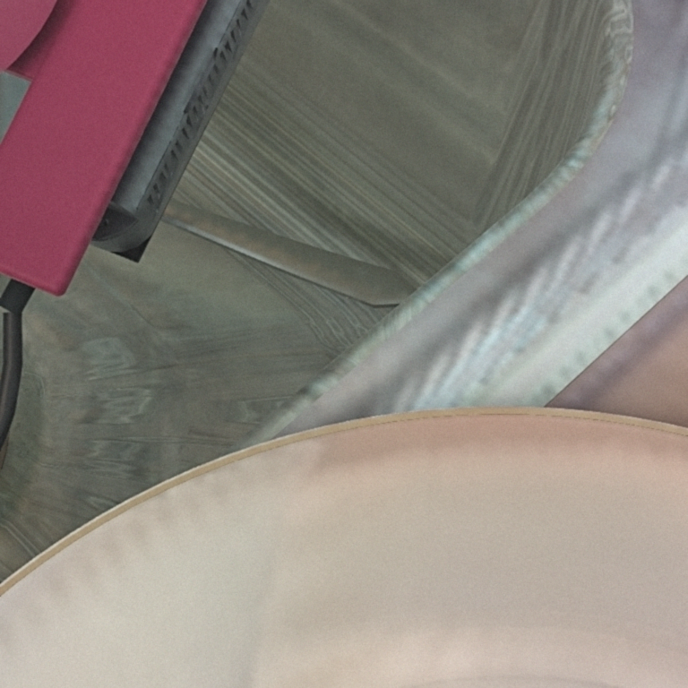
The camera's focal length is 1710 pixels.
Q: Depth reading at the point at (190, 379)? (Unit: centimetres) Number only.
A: 57.9
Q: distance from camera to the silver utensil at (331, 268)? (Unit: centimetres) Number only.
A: 55.0
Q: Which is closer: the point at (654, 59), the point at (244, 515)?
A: point at (244, 515)
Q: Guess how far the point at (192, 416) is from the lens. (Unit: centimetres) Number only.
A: 57.1
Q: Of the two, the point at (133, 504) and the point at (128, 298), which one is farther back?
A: point at (128, 298)
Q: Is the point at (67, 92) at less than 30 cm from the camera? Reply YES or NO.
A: NO
